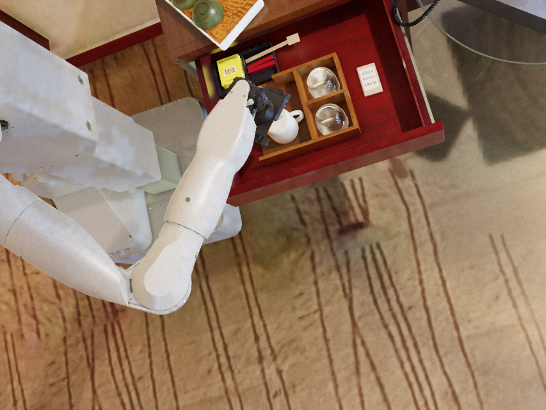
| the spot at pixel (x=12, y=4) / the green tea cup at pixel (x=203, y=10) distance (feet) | 3 |
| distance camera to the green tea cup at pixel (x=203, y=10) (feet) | 5 |
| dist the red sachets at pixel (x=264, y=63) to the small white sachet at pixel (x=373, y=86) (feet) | 1 |
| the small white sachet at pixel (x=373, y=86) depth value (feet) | 5 |
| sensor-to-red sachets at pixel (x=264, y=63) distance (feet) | 5 |
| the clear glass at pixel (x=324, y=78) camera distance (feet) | 5 |
